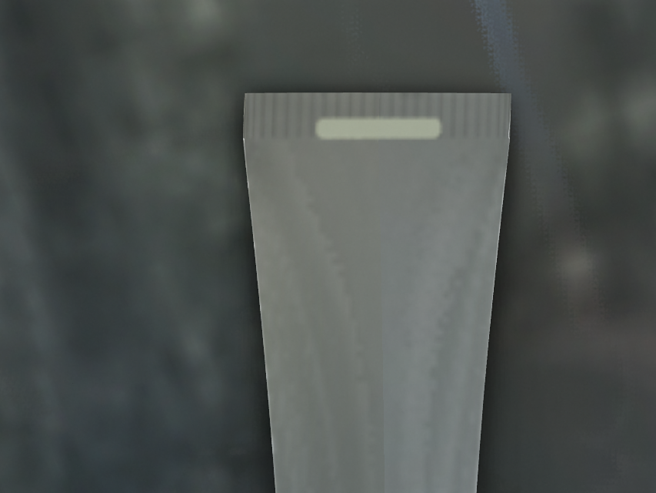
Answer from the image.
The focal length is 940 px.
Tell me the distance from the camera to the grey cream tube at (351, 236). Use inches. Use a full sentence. The camera is 7.0 inches from the grey cream tube at (351, 236).
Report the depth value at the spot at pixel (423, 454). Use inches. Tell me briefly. Roughly 6.8 inches from the viewpoint.
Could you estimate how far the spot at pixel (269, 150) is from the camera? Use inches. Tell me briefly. About 7.1 inches from the camera.
